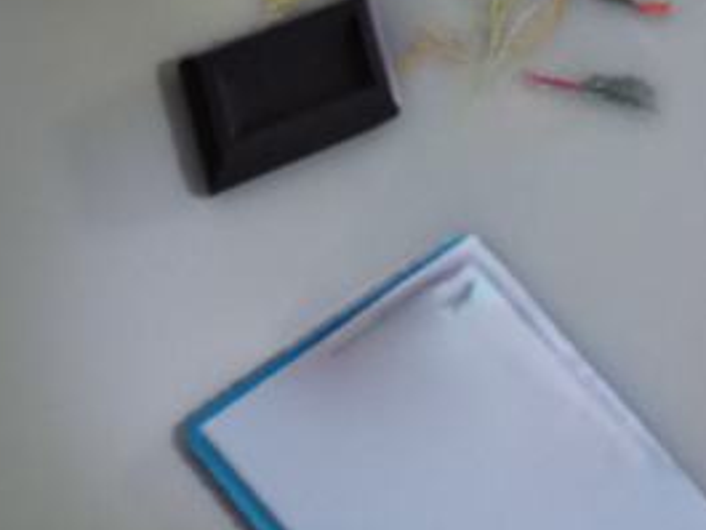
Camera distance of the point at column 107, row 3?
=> 2.47 m
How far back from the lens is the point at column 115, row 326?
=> 2.37 m
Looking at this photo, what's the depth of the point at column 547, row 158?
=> 2.46 m
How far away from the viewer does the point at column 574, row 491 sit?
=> 2.33 m
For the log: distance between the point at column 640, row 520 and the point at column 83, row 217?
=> 0.40 m
